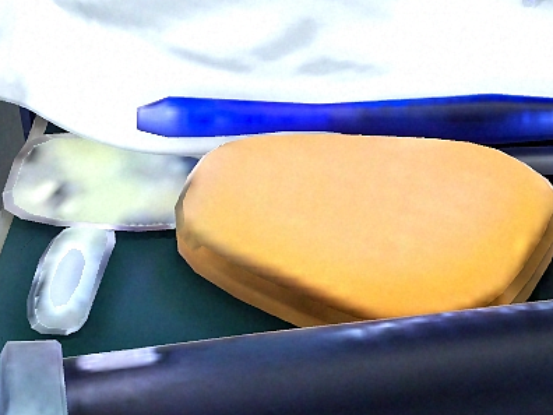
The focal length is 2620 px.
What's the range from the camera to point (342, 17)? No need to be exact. approximately 63 centimeters
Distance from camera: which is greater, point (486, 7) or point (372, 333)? point (486, 7)
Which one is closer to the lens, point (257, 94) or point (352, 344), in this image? point (352, 344)
